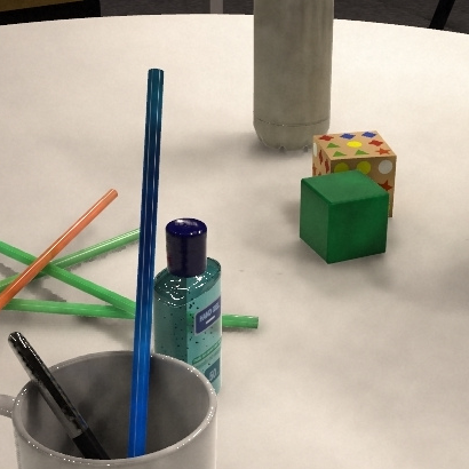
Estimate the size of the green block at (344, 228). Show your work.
Physical size ≈ 7.0 cm
Endpoints: (344, 171), (344, 260)
Apparent size = 260 - 171 = 89 px
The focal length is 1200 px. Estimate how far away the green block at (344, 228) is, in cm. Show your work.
Distance from the camera = focal length × physical size / apparent size = 1200 × 7.0 / 89 = 94.4 cm
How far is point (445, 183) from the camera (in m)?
1.02
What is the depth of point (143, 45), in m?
1.34
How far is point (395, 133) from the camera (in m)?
1.12
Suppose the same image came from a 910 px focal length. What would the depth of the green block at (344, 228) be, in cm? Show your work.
Distance from the camera = focal length × physical size / apparent size = 910 × 7.0 / 89 = 71.6 cm
